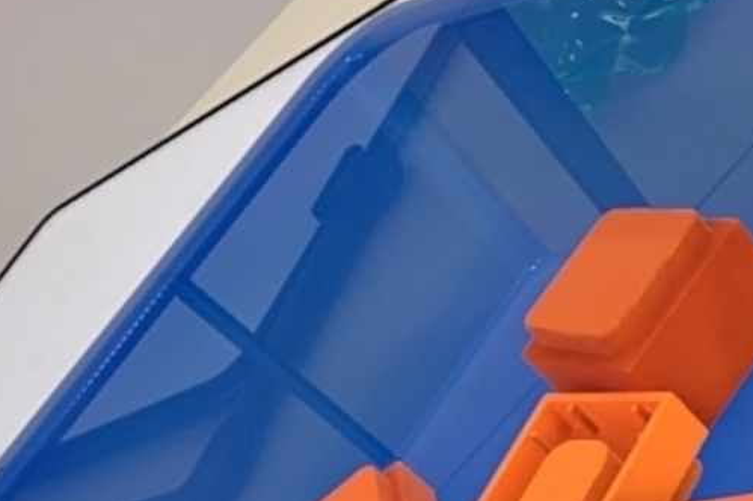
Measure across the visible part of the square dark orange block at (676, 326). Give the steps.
Physical size ≈ 3.6 cm
Opposite edges: (573, 253), (746, 375)
Apparent size = √((746 − 573)² + (375 − 253)²) = 212 px
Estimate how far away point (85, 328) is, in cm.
49.4
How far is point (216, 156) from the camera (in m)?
0.54
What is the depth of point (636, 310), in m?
0.23
